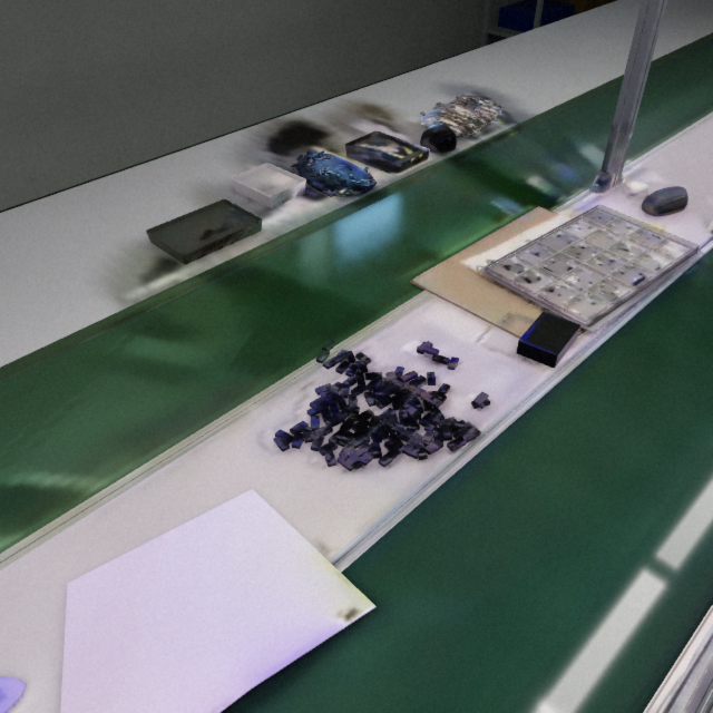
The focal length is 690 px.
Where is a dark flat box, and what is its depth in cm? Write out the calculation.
Pixel: (196, 237)
Edge pixels: (160, 249), (251, 212)
Apparent size = √((251 − 160)² + (249 − 212)²) = 98 px
True size ≈ 25.6 cm
Depth = focal length × true size / apparent size = 690 × 25.6 / 98 = 180.2 cm
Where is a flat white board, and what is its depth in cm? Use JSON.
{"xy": [150, 604], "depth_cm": 97.6}
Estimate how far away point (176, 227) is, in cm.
176.4
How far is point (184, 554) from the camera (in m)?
1.040
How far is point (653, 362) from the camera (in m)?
1.398
